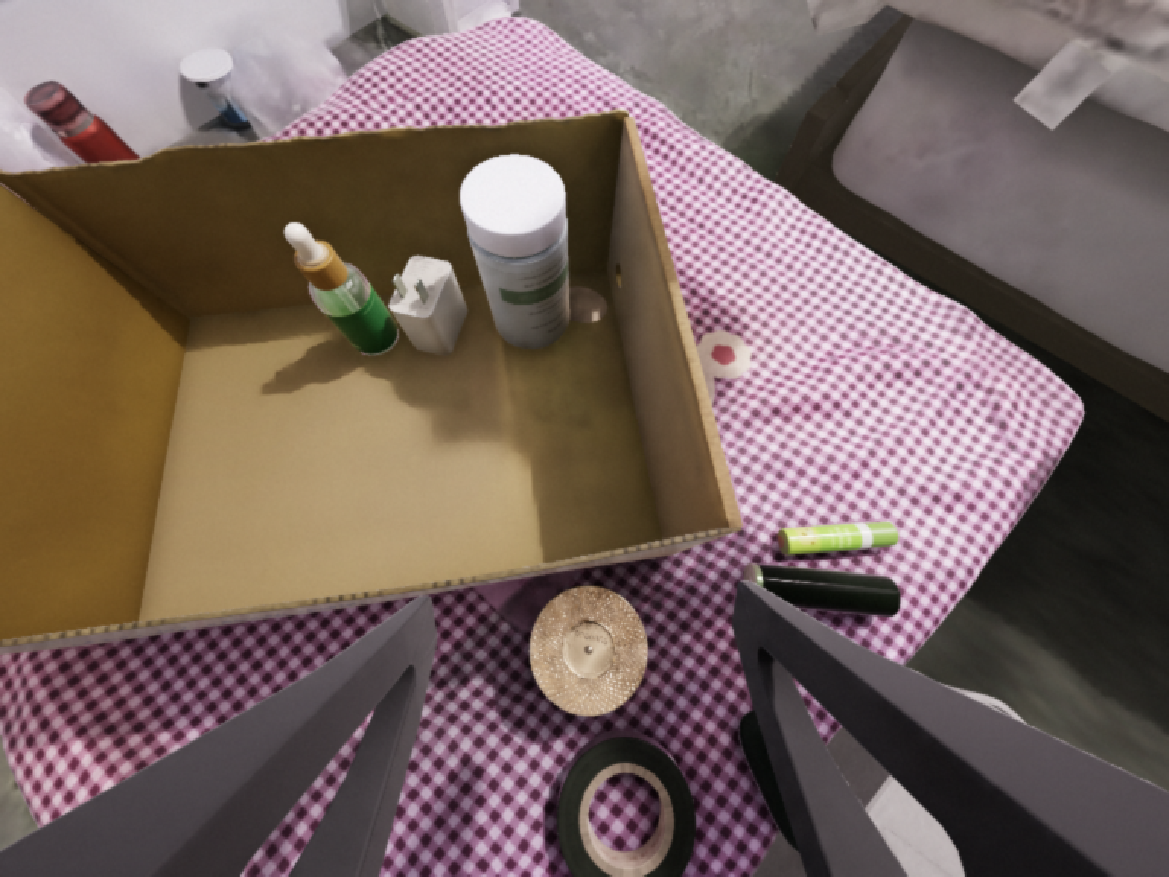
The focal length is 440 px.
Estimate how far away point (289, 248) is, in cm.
26.0
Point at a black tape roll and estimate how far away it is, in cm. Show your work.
Position in the image: (582, 778)
Edges: (557, 803), (693, 803)
Apparent size = 693 - 557 = 136 px
Actual size: about 6.3 cm
Distance = focal length * actual size / apparent size = 440 * 6.3 / 136 = 20.4 cm
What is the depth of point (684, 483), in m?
0.197
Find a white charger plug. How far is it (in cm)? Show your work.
Position in the image: (430, 305)
Edges: (419, 349), (437, 259)
Apparent size = sqrt((437 - 419)^2 + (349 - 259)^2) = 92 px
Actual size: about 5.7 cm
Distance = focal length * actual size / apparent size = 440 * 5.7 / 92 = 27.3 cm
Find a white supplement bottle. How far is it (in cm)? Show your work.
Position in the image: (542, 279)
Edges: (485, 291), (569, 282)
Apparent size = sqrt((569 - 485)^2 + (291 - 282)^2) = 84 px
Actual size: about 4.8 cm
Distance = focal length * actual size / apparent size = 440 * 4.8 / 84 = 25.1 cm
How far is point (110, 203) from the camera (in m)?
0.222
